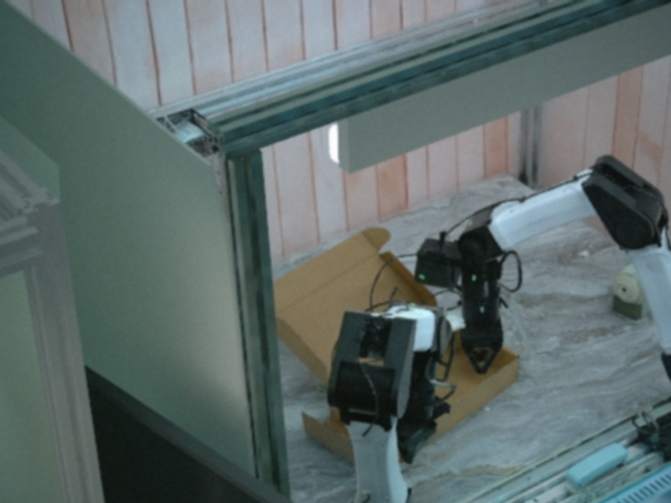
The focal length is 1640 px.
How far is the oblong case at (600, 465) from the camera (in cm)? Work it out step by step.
Actual size ≈ 10.5 cm
Endpoints: (566, 483), (627, 452)
Size in pixels = √((627 − 566)² + (483 − 452)²) = 68 px
Depth = focal length × actual size ÷ size in pixels = 1640 × 10.5 ÷ 68 = 253.2 cm
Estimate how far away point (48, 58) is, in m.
1.672
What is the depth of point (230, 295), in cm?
152.3
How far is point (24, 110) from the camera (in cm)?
180.0
